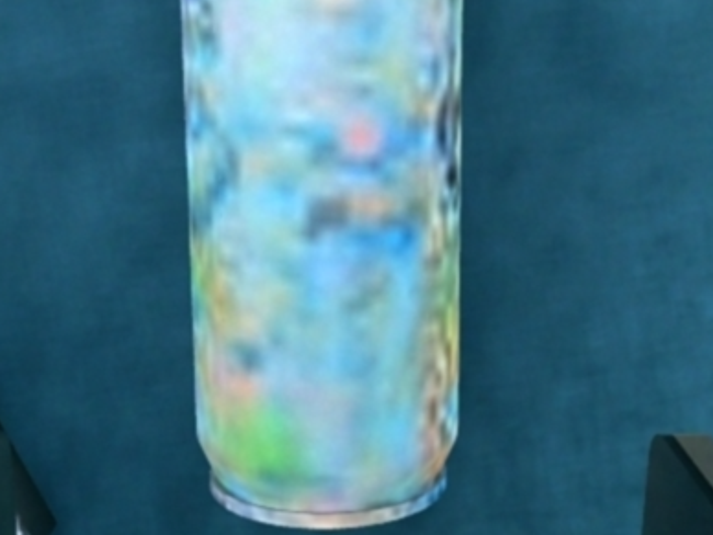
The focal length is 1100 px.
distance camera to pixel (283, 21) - 19.3 cm.
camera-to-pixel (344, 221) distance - 19.9 cm.
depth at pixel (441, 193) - 21.0 cm.
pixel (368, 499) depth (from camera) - 21.3 cm.
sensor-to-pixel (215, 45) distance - 20.0 cm.
